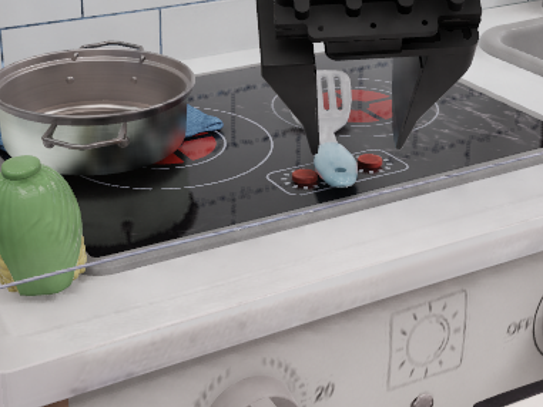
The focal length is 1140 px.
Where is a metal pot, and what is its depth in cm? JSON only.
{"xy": [59, 101], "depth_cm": 59.7}
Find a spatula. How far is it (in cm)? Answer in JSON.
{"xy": [342, 162], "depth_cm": 52.5}
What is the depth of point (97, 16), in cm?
67.3
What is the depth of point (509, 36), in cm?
76.5
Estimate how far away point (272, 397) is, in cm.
45.4
